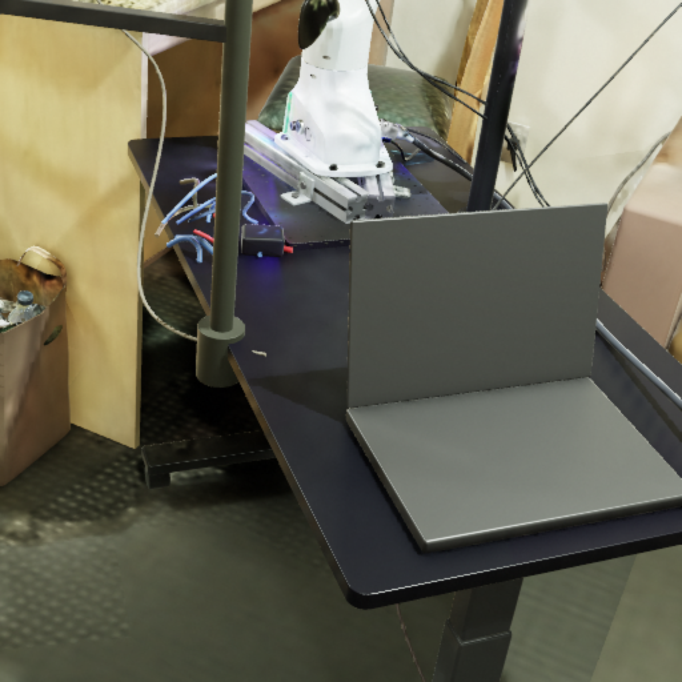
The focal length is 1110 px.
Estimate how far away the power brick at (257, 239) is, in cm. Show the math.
True span ≈ 6.3 cm
Endpoints: (241, 239), (283, 241)
Apparent span = √((283 - 241)² + (241 - 239)²) = 42 px
Depth = focal length · true span / apparent span = 1110 · 6.3 / 42 = 166.5 cm
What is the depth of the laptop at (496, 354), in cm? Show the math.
True span ≈ 38.0 cm
Endpoints: (470, 211), (529, 533)
Apparent span = √((529 - 470)² + (533 - 211)²) = 327 px
Depth = focal length · true span / apparent span = 1110 · 38.0 / 327 = 129.0 cm
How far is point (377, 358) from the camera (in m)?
1.319
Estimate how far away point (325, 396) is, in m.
1.379
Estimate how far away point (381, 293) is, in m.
1.293
